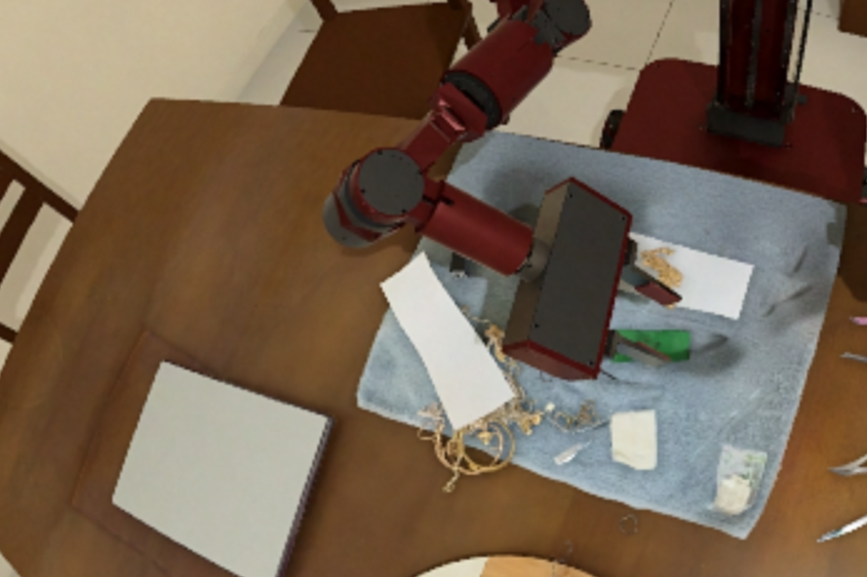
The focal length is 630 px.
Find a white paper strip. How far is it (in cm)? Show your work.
Location: (418, 315)
Opposite edges: (419, 354), (469, 324)
Size in pixels = √((469 - 419)² + (354 - 324)²) = 58 px
Real size ≈ 6.8 cm
Depth = focal length · real size / size in pixels = 630 · 6.8 / 58 = 73.9 cm
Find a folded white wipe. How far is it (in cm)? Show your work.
Location: (630, 450)
Opposite edges: (633, 412), (633, 466)
Size in pixels = 466 - 412 = 54 px
Real size ≈ 5.7 cm
Depth = focal length · real size / size in pixels = 630 · 5.7 / 54 = 66.5 cm
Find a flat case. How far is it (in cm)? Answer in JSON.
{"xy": [188, 470], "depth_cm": 73.7}
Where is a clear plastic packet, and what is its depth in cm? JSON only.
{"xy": [740, 495], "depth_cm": 57.1}
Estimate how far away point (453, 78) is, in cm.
54.9
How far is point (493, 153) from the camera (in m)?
0.834
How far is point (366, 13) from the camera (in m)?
1.499
